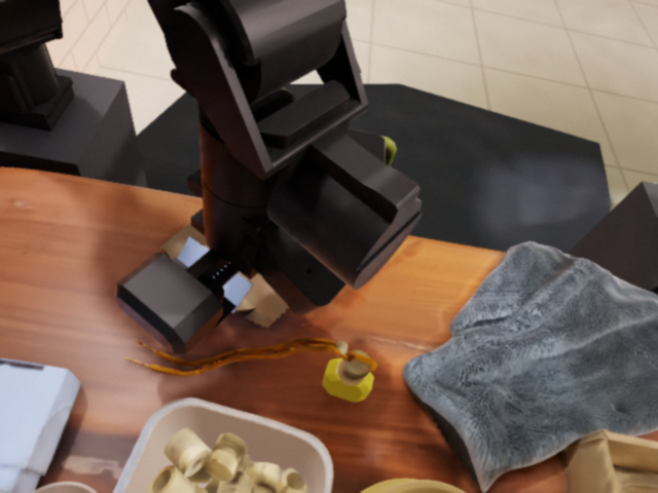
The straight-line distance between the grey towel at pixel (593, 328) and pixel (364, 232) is 30.9 cm.
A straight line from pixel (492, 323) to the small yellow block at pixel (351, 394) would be 15.4 cm long.
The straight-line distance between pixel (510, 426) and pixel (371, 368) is 12.5 cm.
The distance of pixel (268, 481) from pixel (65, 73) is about 50.2 cm.
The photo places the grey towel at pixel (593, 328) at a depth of 41.9 cm.
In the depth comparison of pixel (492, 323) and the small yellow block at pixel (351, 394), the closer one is the small yellow block at pixel (351, 394).
